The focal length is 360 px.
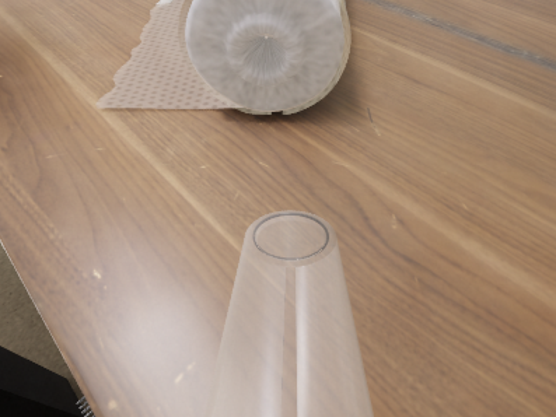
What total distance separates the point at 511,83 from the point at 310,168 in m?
0.23

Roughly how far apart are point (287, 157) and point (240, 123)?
0.191 feet

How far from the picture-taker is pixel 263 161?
28.0 cm

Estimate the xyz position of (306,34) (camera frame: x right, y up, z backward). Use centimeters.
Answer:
(2.1, 12.5, -25.7)

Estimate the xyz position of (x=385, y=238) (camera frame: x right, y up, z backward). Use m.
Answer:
(0.071, -0.020, -0.233)

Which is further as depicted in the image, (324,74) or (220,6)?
(324,74)

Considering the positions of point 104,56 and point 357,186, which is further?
point 104,56

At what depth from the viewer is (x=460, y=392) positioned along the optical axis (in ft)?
0.58

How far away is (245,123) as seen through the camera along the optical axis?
0.31 metres

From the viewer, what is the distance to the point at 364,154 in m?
0.28

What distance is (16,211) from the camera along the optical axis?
257mm

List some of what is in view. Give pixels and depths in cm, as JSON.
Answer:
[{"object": "clear plastic cup", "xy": [261, 399], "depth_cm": 11.9}]

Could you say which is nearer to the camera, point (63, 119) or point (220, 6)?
point (220, 6)

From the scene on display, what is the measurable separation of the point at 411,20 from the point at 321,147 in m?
0.25

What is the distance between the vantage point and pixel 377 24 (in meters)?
0.42

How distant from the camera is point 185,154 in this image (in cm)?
28.8

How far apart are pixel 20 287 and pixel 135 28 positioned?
44.26 inches

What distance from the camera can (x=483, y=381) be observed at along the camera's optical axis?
0.18 meters
